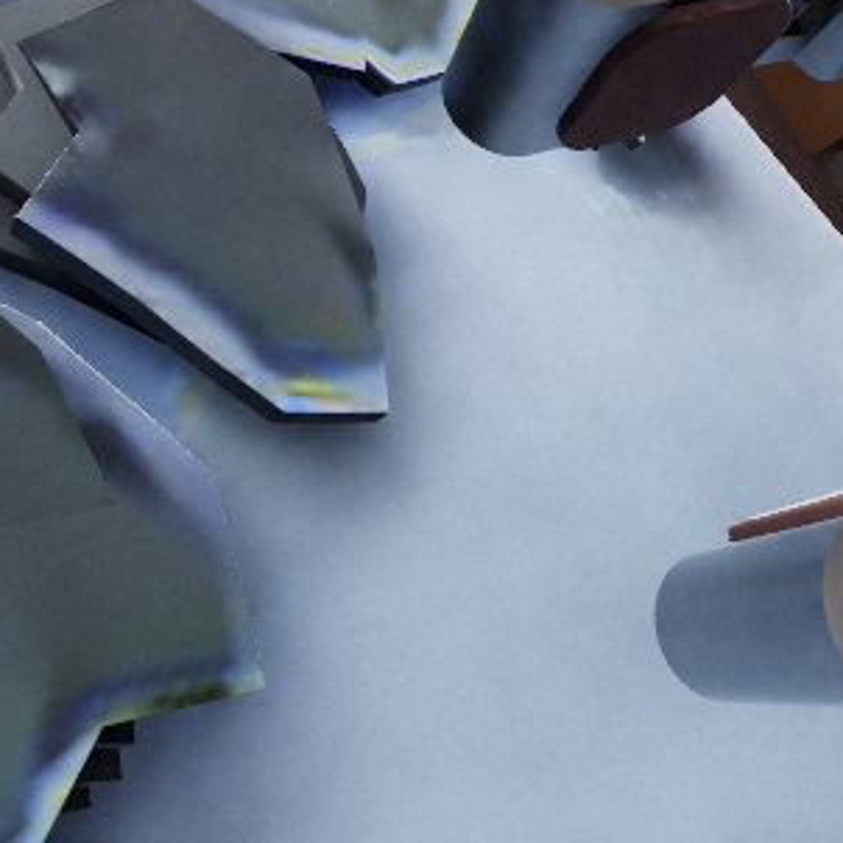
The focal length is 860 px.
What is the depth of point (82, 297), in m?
0.135
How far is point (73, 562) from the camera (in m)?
0.103
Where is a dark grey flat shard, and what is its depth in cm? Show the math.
Location: (269, 263)
Edge pixels: (22, 55), (379, 314)
Apparent span = sqrt((379 - 22)^2 + (314 - 55)^2) = 441 px
Physical span ≈ 7.1 cm
Depth = focal length * physical span / apparent span = 860 * 7.1 / 441 = 13.8 cm
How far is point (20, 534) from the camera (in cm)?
10.1
